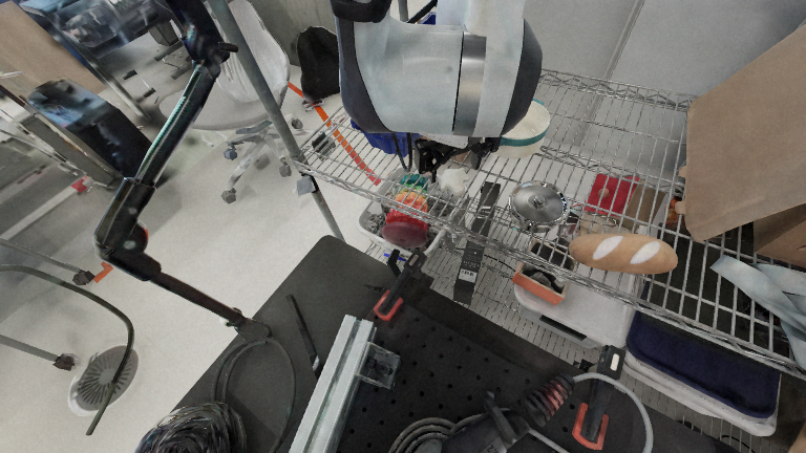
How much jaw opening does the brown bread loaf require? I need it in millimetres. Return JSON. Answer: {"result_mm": 56}
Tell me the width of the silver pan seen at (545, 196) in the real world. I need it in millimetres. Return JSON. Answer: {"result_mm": 97}
